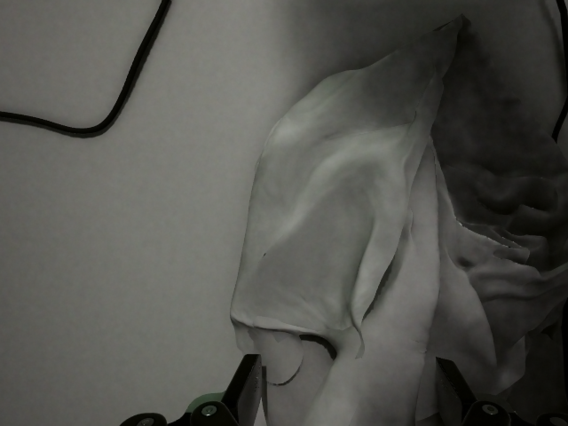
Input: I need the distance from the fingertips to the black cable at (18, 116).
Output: Straight-line range from the fingertips to the black cable at (18, 116): 254 mm.
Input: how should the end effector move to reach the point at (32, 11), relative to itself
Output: My fingers reach the point at (32, 11) once I move 197 mm to the left, 193 mm up and 74 mm forward.
